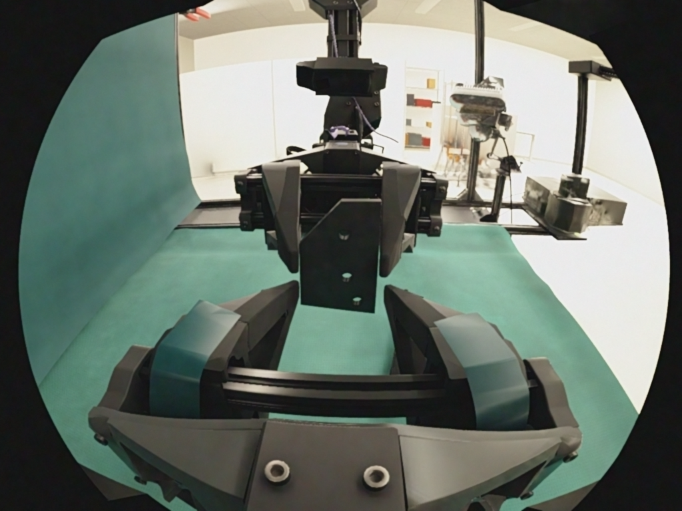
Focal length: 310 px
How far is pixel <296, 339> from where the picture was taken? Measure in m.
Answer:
0.341
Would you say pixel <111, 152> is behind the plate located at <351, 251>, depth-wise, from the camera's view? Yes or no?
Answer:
yes
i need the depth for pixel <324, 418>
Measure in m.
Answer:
0.249
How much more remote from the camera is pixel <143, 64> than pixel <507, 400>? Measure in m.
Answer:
0.384
